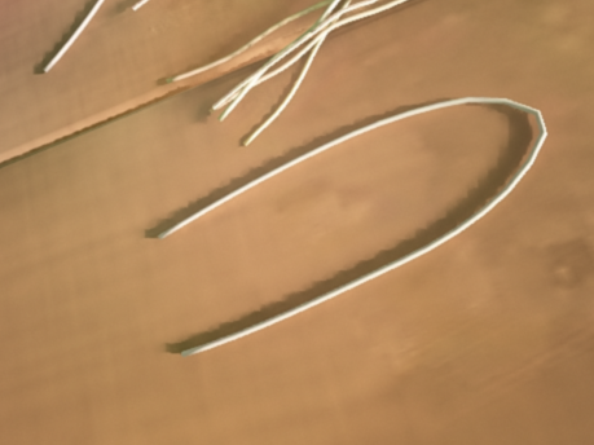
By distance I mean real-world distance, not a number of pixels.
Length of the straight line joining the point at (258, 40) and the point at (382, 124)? 1.9 in
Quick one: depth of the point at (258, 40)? 5.5 in
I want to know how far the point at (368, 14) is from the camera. 5.4 in
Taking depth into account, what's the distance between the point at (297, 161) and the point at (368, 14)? 2.0 in
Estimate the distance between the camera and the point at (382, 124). 5.0 in
